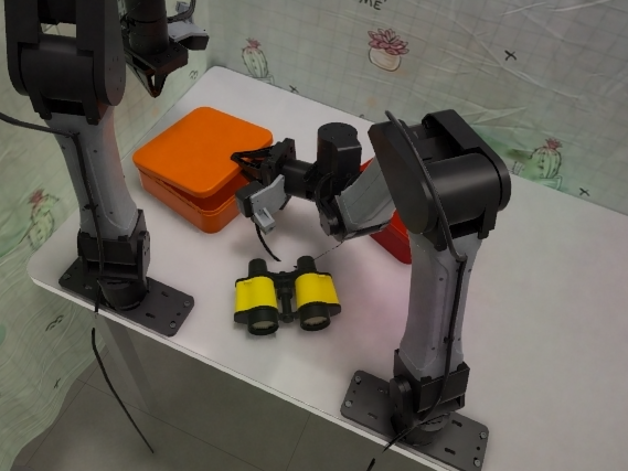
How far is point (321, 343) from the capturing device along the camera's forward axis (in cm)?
77.9

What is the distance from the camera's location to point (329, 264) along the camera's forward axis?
2.832 feet

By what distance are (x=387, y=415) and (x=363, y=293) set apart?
19.6 centimetres

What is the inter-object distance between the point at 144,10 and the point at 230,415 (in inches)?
42.43

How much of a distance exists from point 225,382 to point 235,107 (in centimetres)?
80.2

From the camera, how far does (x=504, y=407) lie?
75.0 centimetres

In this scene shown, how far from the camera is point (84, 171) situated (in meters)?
0.57

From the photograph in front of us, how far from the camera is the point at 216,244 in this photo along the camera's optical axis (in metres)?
0.86

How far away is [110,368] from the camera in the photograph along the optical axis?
4.813 feet

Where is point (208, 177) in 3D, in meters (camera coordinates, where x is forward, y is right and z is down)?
(0.813, -0.166, -0.092)

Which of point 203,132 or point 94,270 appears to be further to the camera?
point 203,132

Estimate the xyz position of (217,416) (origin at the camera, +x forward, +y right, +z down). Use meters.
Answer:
(1.422, -0.262, 0.494)

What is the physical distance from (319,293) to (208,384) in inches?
32.69

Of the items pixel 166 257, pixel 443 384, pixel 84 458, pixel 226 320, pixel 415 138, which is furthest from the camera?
pixel 84 458

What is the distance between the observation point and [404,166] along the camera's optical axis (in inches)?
18.76

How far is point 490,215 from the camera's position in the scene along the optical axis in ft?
1.61

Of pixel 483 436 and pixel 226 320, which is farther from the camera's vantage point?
pixel 226 320

